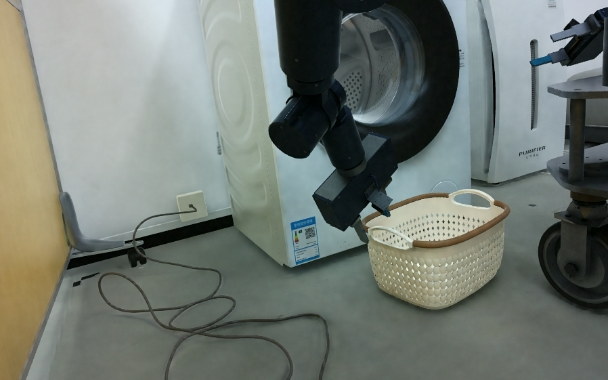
Is distance camera to the surface at (264, 218) smaller than 50 cm? Format: JSON
=> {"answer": false}
Who's closer to the camera, the cream laundry basket at (421, 268) or the surface at (195, 239)? Format: JSON
=> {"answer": "cream laundry basket at (421, 268)"}
The surface at (568, 107) is it farther from camera than the surface at (285, 37)? Format: JSON
=> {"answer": true}
closest to cam between the surface at (545, 8) and the surface at (205, 321)? Format: JSON
=> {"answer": "surface at (205, 321)"}
Can you estimate how far the surface at (234, 148) is from the cream laundry basket at (421, 268) (cm)? Format: JSON
=> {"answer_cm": 66.1}
What is the distance between the camera and the surface at (234, 148) (cm)? Format: JSON
=> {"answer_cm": 123.9}
If you stretched a string from the surface at (195, 239) straight to the surface at (264, 218), how long would it be (cm)? Format: JSON
=> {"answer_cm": 38.3}
